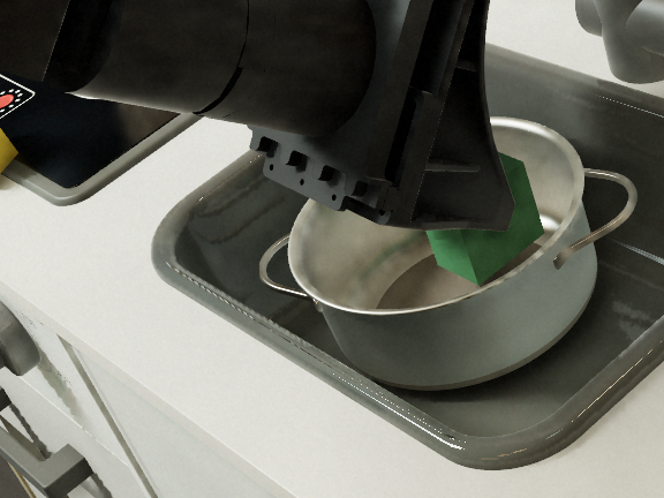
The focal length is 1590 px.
Query: how far away is pixel (145, 389) from the camera in this shot
Answer in metres. Answer in a sentence.
Result: I'd say 0.590 m.
Query: What depth does the camera see pixel (50, 113) at? Answer in metres. Answer in a sentence.
Result: Pixel (50, 113) sits about 0.777 m away.
Query: i need the depth for pixel (455, 268)
Answer in metres. Answer in a sentence.
Result: That's 0.647 m.
Query: Pixel (145, 389) from pixel (189, 253), distance? Answer in metres. Tell me briefly.
Result: Around 0.086 m.
Query: Which one is closer to the lens, pixel (189, 253) or pixel (317, 95), in this image? Tell me briefly.
Result: Pixel (317, 95), it seems.
Query: Which would the camera see as farther away: pixel (291, 304) or pixel (517, 337)? Answer in a sentence.
Result: My answer is pixel (291, 304).
Query: Give me the direct distance from pixel (317, 95) to pixel (50, 113). Answer in metres. Answer in a sentence.
Result: They're about 0.269 m apart.
